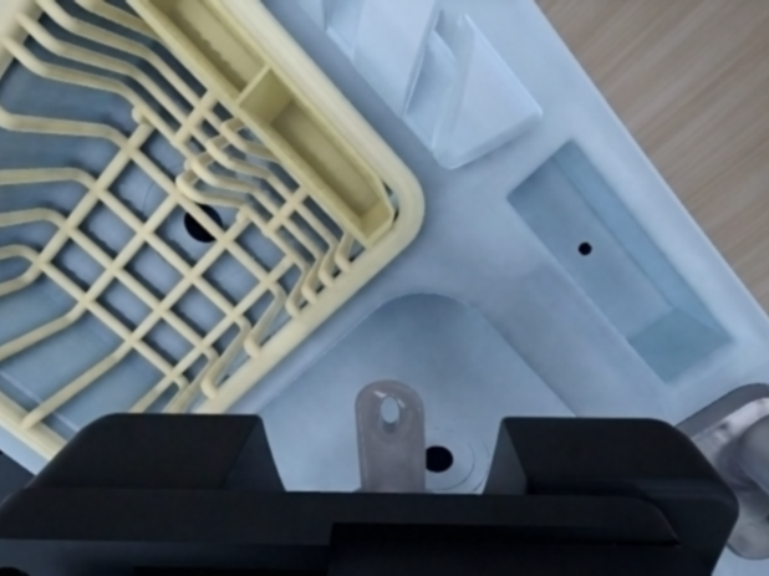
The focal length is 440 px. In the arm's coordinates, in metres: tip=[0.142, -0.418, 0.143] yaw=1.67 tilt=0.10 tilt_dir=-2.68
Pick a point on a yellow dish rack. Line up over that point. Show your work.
Yellow dish rack: pixel (264, 52)
Going straight down, the gripper lands at: (400, 372)
Error right in the picture ≈ -0.037 m
Error up in the picture ≈ 0.139 m
Picture right, in the arm's axes = (cos(yaw), sin(yaw)) = (cos(1.67), sin(1.67)) = (-0.099, 0.995)
Picture up, in the arm's axes = (-sin(yaw), cos(yaw)) = (-0.995, -0.099)
Move = error right × picture right + error up × picture up = -0.037 × (-0.099, 0.995) + 0.139 × (-0.995, -0.099) = (-0.135, -0.051) m
Target = tip + move = (0.142, -0.418) + (-0.135, -0.051) = (0.007, -0.469) m
Distance to move = √((-0.135)² + (-0.051)²) = 0.144 m
Already lined up (within 0.02 m)? 0.144 ≥ 0.02, so no
